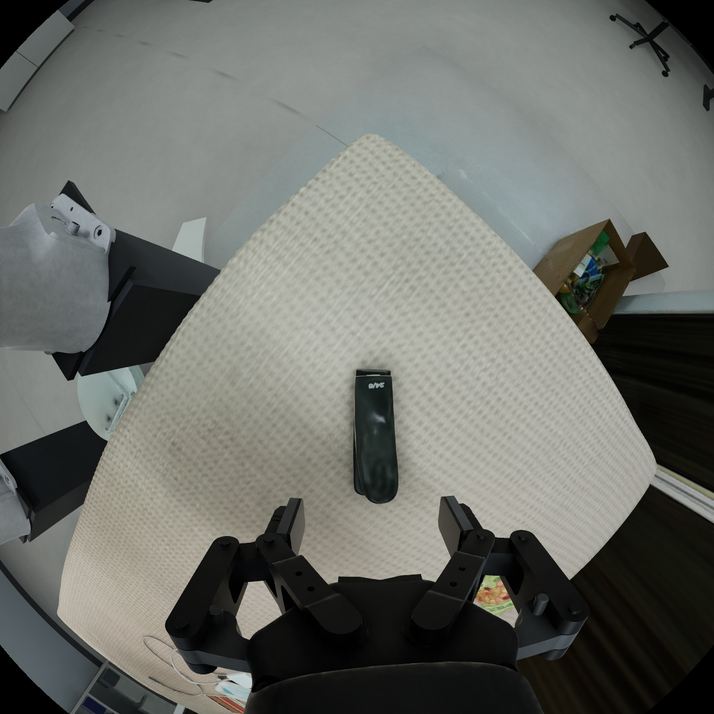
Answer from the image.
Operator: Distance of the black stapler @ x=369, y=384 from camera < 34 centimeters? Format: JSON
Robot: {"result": true}
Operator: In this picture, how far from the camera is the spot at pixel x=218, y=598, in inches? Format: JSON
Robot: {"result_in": 3.2}
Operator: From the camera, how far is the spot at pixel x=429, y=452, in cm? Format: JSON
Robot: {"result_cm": 28.6}
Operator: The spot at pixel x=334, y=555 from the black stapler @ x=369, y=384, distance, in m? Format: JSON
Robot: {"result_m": 0.203}
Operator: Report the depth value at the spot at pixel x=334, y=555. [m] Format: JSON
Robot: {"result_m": 0.298}
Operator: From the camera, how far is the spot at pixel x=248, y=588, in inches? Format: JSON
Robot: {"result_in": 12.0}
